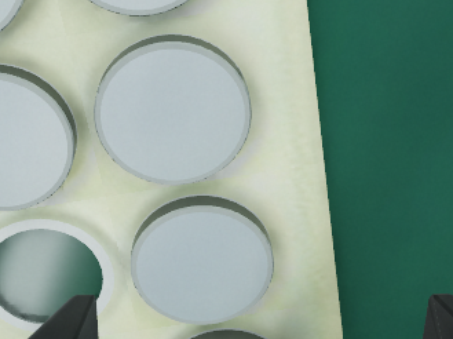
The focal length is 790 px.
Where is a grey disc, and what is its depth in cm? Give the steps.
Pixel: (201, 240)
Endpoints: (130, 260), (273, 260)
Apparent size = 273 - 130 = 143 px
Real size ≈ 2.7 cm
Depth = focal length * real size / apparent size = 790 * 2.7 / 143 = 14.9 cm
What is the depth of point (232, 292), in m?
0.150
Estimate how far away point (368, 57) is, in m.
0.138
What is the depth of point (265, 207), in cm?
14.8
